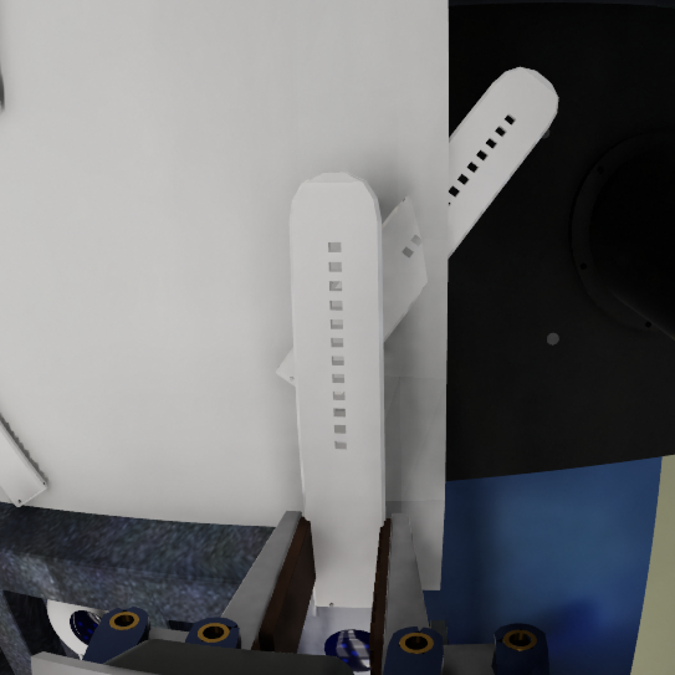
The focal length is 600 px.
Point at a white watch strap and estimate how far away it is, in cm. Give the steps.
Pixel: (337, 528)
Opposite edges: (295, 391), (383, 388)
Span in pixels = √((383 - 295)² + (391 - 388)²) = 88 px
Real span ≈ 2.1 cm
Depth = focal length · real span / span in pixels = 600 · 2.1 / 88 = 14.3 cm
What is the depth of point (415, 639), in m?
0.098
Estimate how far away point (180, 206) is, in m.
0.174
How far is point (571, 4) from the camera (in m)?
0.474
